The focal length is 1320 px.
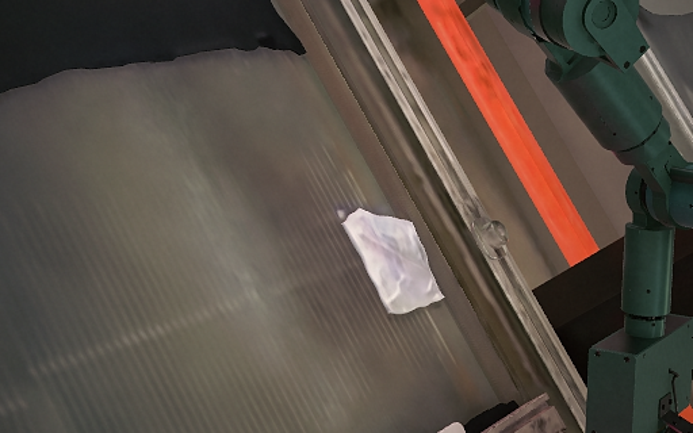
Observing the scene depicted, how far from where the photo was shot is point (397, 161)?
1.49 metres

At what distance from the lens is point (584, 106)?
105.0 centimetres

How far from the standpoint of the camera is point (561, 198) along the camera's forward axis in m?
2.27

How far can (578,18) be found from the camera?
901 millimetres

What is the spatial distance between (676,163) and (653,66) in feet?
3.29

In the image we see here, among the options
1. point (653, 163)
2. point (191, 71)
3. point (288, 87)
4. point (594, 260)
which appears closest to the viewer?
point (653, 163)

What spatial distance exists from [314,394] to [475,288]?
33.2 cm

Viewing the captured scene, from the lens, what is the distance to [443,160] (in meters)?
1.50

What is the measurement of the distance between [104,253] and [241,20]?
39.3 centimetres

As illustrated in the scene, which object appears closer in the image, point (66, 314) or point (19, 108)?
point (66, 314)

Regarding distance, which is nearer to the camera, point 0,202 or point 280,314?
point 0,202

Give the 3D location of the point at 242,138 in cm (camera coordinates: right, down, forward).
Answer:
(-10.2, -7.7, 130.0)

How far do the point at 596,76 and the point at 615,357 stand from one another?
10.25 inches

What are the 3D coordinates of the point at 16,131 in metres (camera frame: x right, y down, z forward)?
(-0.272, -0.070, 1.091)

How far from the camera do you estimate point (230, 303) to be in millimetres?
1170

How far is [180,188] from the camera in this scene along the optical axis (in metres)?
1.20

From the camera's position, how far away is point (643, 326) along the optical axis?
1184 mm
